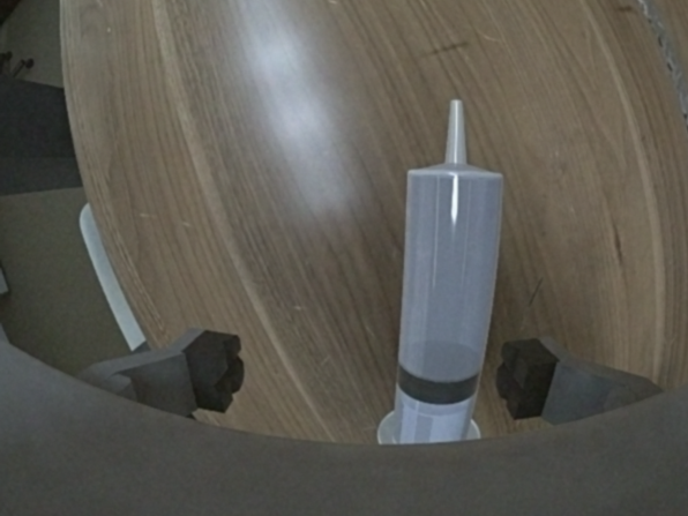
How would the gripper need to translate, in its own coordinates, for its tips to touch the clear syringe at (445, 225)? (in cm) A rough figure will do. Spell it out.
three centimetres right / three centimetres up / five centimetres forward
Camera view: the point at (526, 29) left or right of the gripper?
right
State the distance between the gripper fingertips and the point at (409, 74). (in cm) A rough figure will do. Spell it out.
fifteen centimetres
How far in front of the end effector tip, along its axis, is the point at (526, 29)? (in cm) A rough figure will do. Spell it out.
ten centimetres
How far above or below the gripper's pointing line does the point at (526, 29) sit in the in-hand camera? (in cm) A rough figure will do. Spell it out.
fifteen centimetres up
